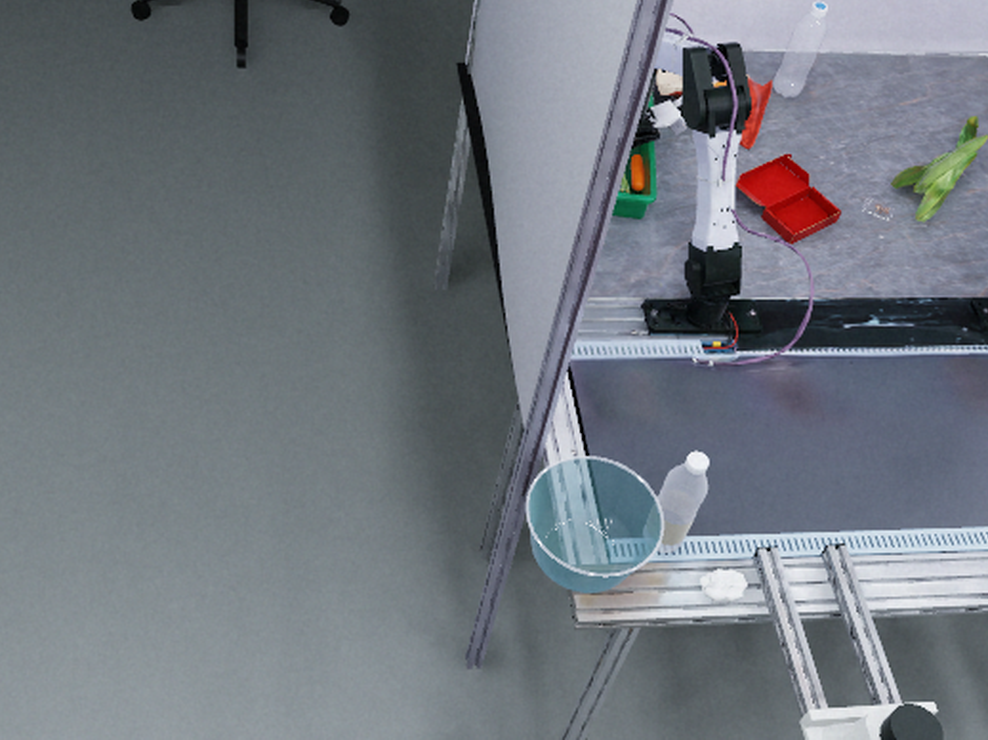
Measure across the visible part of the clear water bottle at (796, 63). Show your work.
True size ≈ 18.2 cm
Edge pixels: (784, 95), (816, 15)
Size in pixels = √((816 - 784)² + (95 - 15)²) = 86 px
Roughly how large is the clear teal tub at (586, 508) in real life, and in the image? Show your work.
True size ≈ 19.7 cm
Edge pixels: (595, 456), (595, 593)
Size in pixels = 593 - 456 = 137 px
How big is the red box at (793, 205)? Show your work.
True size ≈ 17.0 cm
Edge pixels: (758, 166), (816, 231)
Size in pixels = √((816 - 758)² + (231 - 166)²) = 87 px
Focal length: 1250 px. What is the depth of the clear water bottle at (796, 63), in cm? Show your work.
Depth = focal length · true size / size in pixels = 1250 · 18.2 / 86 = 264.5 cm
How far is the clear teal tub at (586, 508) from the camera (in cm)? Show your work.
Depth = focal length · true size / size in pixels = 1250 · 19.7 / 137 = 179.7 cm
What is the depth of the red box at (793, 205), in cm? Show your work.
Depth = focal length · true size / size in pixels = 1250 · 17.0 / 87 = 244.3 cm
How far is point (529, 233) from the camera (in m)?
2.00
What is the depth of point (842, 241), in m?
2.31
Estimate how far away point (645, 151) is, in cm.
235.3
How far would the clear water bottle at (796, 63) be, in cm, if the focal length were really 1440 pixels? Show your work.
Depth = focal length · true size / size in pixels = 1440 · 18.2 / 86 = 304.7 cm
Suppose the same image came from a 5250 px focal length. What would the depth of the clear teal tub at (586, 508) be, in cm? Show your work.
Depth = focal length · true size / size in pixels = 5250 · 19.7 / 137 = 754.9 cm
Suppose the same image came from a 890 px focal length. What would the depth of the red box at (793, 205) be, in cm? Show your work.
Depth = focal length · true size / size in pixels = 890 · 17.0 / 87 = 173.9 cm
